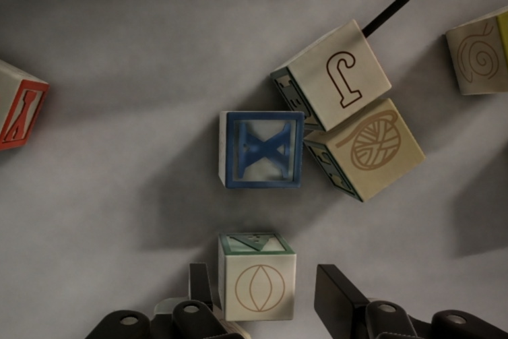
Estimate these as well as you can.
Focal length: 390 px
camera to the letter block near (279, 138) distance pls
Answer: 15.1 cm
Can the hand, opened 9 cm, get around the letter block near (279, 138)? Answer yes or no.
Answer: yes
